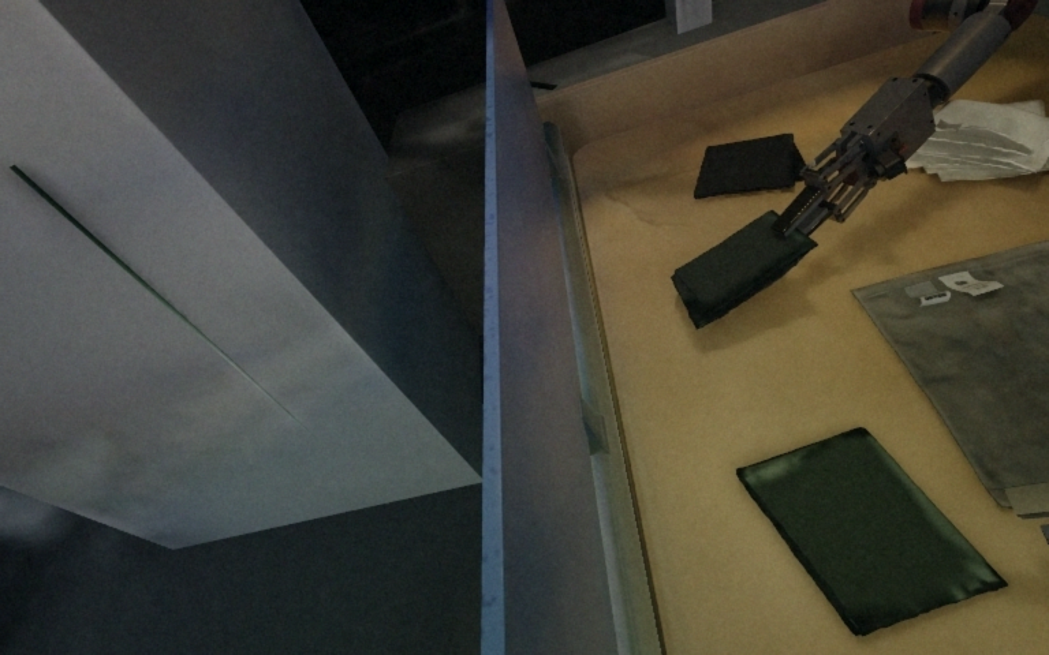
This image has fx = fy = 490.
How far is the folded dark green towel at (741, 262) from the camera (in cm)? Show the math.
Actual span ≈ 8.7 cm
Edge pixels: (726, 238), (760, 291)
Span in pixels = √((760 − 726)² + (291 − 238)²) = 63 px
Distance from the camera = focal length × actual span ÷ span in pixels = 490 × 8.7 ÷ 63 = 67.7 cm
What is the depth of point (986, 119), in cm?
72.1
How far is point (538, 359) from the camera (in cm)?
35.0
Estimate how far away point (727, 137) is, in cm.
96.5
